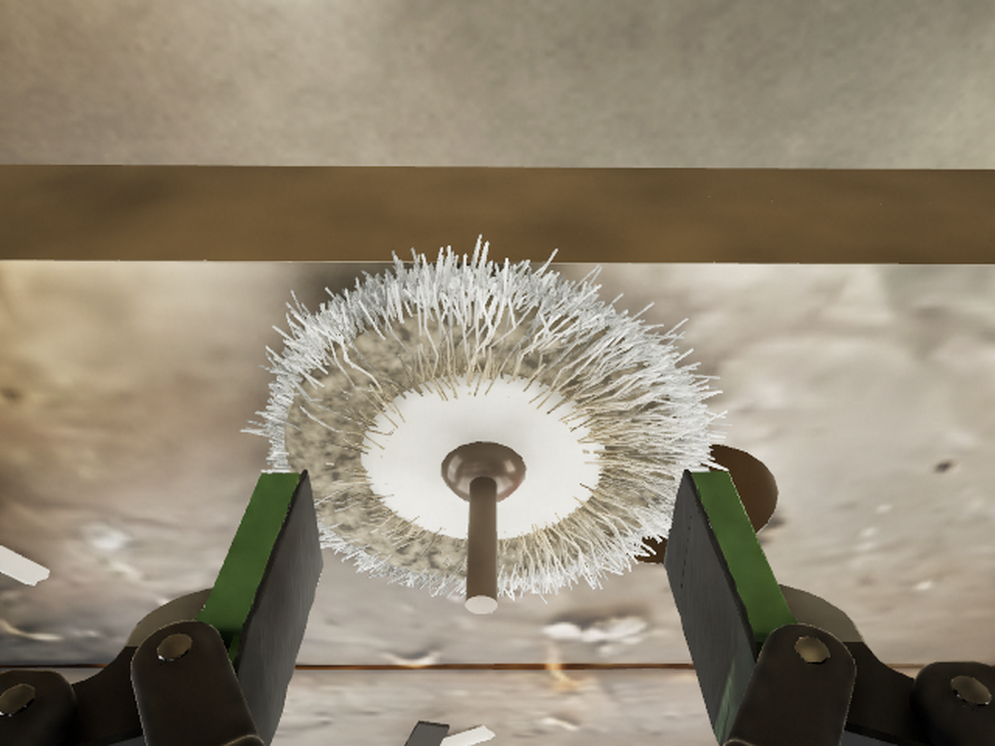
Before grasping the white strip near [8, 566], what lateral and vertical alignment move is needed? Approximately 13.1 cm left and 4.7 cm down.
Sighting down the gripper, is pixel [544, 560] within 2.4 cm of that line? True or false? false
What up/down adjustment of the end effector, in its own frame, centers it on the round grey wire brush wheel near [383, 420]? Shift 1.2 cm up.
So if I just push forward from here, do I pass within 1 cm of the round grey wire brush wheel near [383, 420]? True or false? false
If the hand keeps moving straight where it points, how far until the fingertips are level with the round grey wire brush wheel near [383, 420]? Close to 0.9 cm.
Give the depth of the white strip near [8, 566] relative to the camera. Roughly 20.2 cm from the viewpoint.
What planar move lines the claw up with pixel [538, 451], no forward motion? Translate 0.9 cm right and 0.3 cm up.
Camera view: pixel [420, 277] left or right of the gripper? My answer: left.
